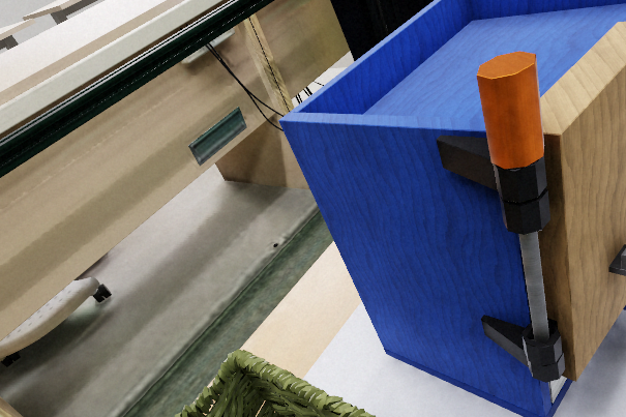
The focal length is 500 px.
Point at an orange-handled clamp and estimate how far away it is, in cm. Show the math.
Location: (508, 108)
Endpoints: (505, 53), (516, 167)
Span in pixels = sqrt((516 - 505)^2 + (167 - 53)^2) = 115 px
Actual span: about 3.1 cm
Distance = focal length * actual span / span in pixels = 500 * 3.1 / 115 = 13.5 cm
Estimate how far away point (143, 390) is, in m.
1.361
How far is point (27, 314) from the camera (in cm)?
118.2
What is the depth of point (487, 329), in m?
0.236
